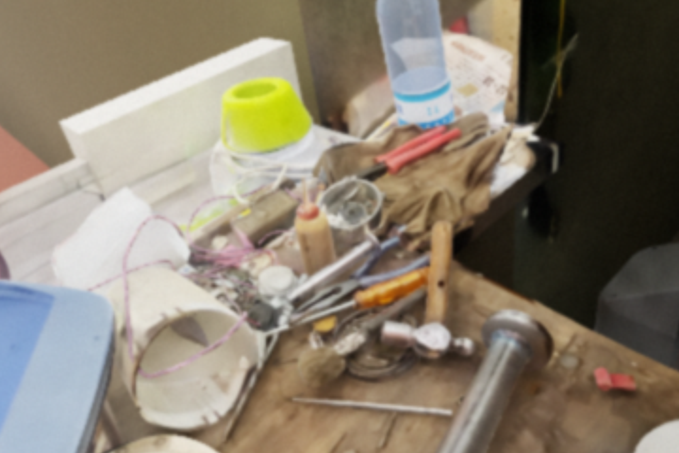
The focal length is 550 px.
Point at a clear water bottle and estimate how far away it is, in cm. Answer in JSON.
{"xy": [427, 108], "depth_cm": 80.2}
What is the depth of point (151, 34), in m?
1.71
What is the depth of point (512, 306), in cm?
56.1
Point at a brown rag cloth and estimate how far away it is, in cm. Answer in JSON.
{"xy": [438, 184], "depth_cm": 69.9}
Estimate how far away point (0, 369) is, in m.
0.43
